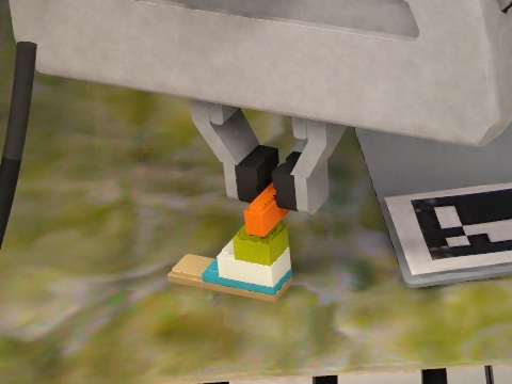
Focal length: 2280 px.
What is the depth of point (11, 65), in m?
1.090
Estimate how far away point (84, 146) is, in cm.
101.2
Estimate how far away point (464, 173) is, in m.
0.964
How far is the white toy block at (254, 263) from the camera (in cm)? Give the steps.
Physical size: about 2.9 cm
Edge pixels: (216, 258), (290, 269)
Size in the image = sqrt((290 - 216)^2 + (269 - 258)^2) = 75 px
Distance from the camera = focal length * physical size / size in the image = 2280 * 2.9 / 75 = 88.2 cm
